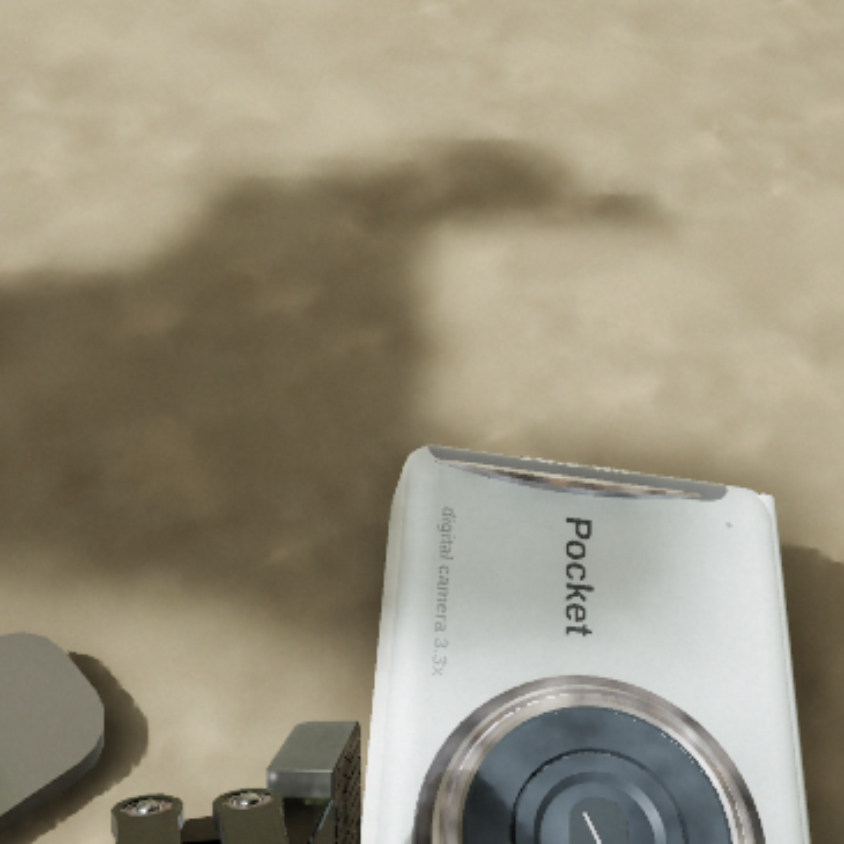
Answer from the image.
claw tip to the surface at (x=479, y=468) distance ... 72mm
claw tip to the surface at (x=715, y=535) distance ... 68mm
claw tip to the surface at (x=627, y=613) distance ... 51mm
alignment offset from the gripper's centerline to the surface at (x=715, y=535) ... 14mm right, 20mm up
